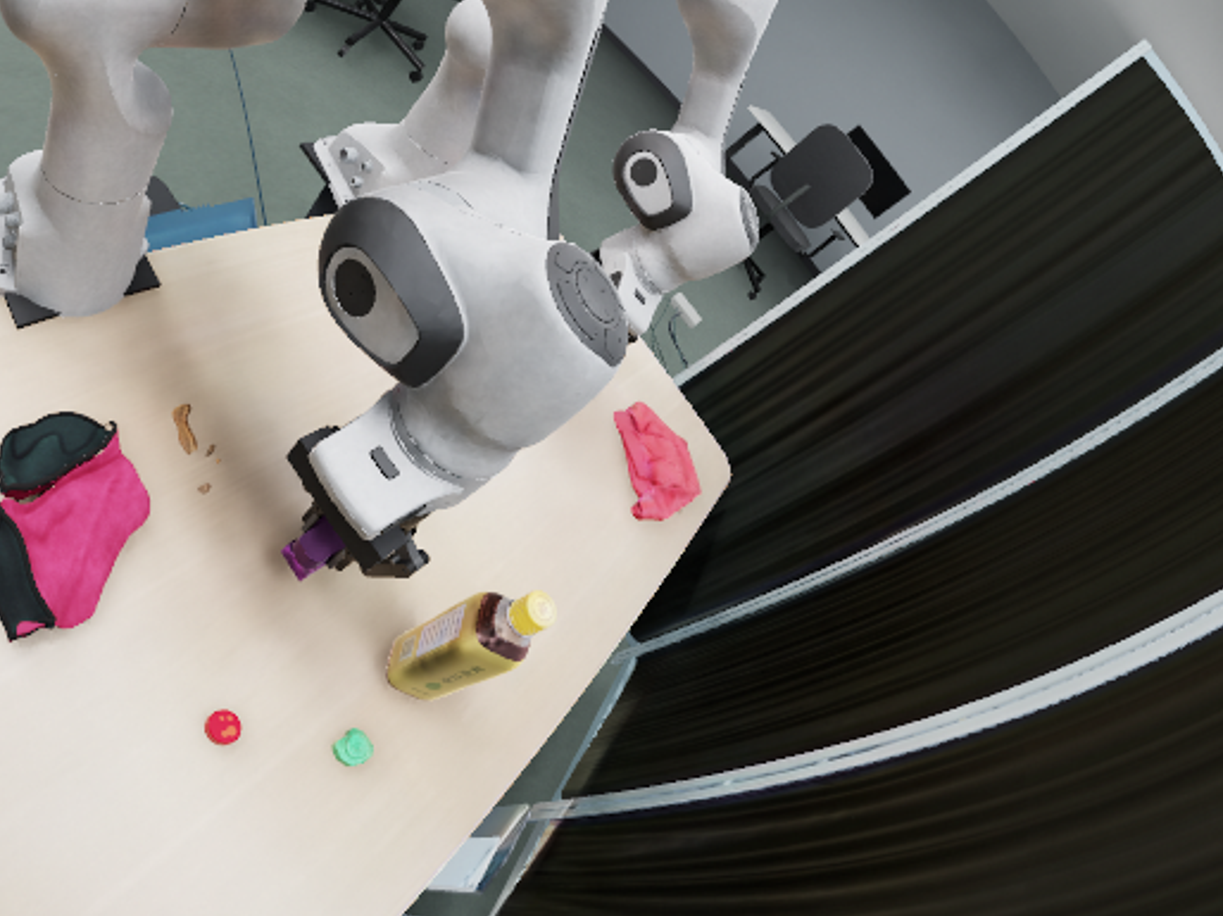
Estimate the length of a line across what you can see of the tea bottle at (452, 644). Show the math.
Real size ≈ 6.7 cm
Endpoints: (437, 615), (472, 684)
Size in pixels = √((472 − 437)² + (684 − 615)²) = 77 px
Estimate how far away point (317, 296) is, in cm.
77.0
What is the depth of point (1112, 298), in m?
0.768
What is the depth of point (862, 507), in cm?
115.1
